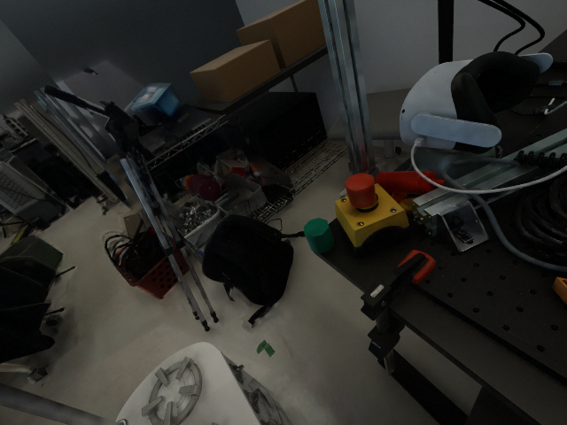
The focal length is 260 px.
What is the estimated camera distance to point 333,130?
49.58 inches

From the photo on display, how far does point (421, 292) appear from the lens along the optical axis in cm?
30.3

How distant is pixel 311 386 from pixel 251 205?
3.109ft

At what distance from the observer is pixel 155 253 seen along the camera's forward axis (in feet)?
4.891

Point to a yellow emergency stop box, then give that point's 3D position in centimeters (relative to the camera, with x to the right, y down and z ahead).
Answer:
(383, 217), at (13.0, 0.6, 33.5)

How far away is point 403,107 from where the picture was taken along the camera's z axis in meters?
0.379

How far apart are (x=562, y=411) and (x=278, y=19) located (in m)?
1.491

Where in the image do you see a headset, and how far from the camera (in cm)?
(431,112), 35.1 cm

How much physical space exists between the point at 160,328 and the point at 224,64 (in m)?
1.317

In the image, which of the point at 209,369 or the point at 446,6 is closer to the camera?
the point at 446,6

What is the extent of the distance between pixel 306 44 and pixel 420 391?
1.548m

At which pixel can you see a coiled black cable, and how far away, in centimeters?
(559, 253), 25.9 centimeters

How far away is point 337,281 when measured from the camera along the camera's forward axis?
1.170 m

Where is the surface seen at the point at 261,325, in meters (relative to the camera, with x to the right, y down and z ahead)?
(-0.096, 0.501, 1.142)

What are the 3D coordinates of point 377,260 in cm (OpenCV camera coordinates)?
(13.1, 6.7, 35.7)

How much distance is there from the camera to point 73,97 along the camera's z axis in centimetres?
74.2

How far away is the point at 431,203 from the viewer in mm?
343

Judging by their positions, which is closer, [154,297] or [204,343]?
[204,343]

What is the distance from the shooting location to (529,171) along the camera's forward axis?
31.6cm

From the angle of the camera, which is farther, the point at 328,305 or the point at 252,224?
the point at 252,224
